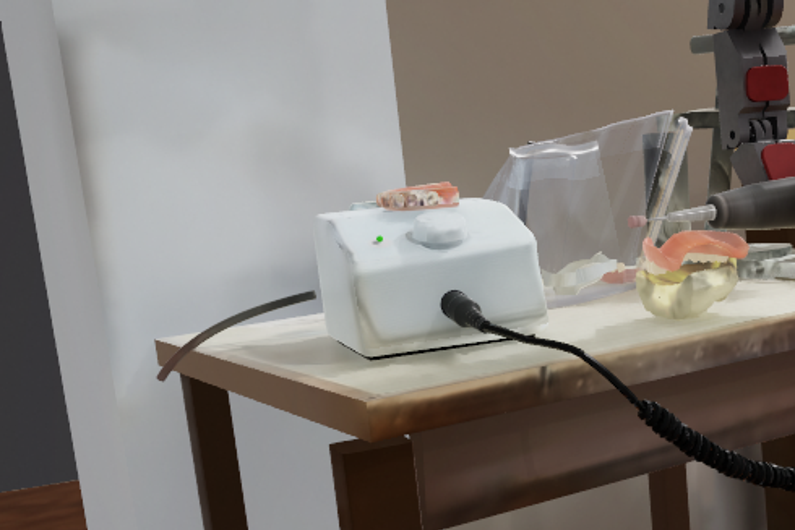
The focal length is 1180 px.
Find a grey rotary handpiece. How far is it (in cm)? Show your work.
Pixel: (758, 214)
Endpoints: (752, 185), (758, 229)
Span in pixels = sqrt((758 - 752)^2 + (229 - 185)^2) = 44 px
Actual span ≈ 2.6 cm
Distance from the camera = focal length * actual span / span in pixels = 1180 * 2.6 / 44 = 69.7 cm
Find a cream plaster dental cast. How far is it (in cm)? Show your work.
Pixel: (703, 284)
Endpoints: (639, 298), (736, 285)
Span in pixels = sqrt((736 - 639)^2 + (298 - 285)^2) = 98 px
Actual span ≈ 6.1 cm
Distance from the camera = focal length * actual span / span in pixels = 1180 * 6.1 / 98 = 73.4 cm
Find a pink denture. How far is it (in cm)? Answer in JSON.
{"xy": [430, 196], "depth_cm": 71.7}
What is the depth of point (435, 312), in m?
0.683
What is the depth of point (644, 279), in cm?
73.8
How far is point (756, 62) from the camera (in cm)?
72.6
